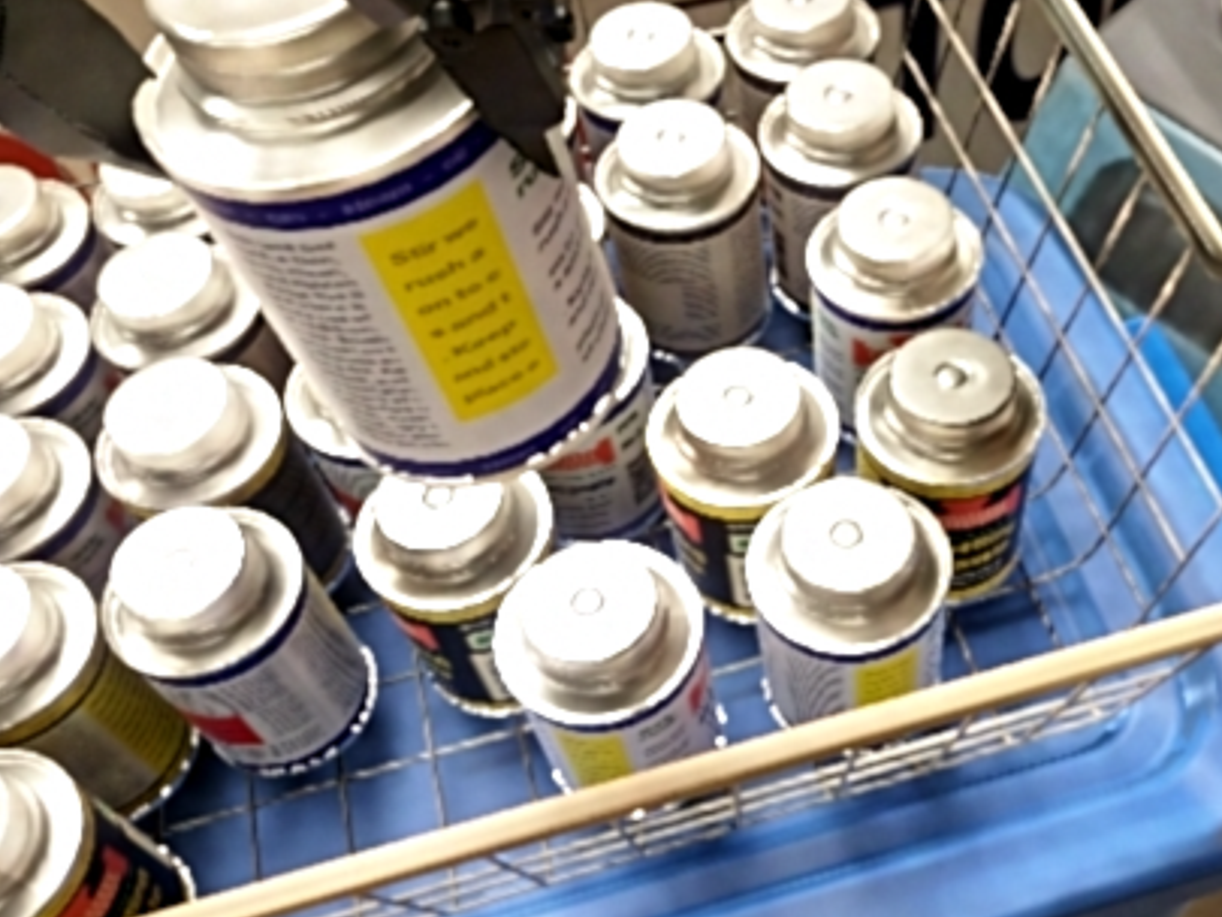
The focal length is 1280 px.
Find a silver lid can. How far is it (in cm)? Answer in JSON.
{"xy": [212, 610], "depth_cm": 41.4}
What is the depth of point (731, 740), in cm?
51.0
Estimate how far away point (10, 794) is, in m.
0.38
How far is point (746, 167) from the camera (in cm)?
52.8
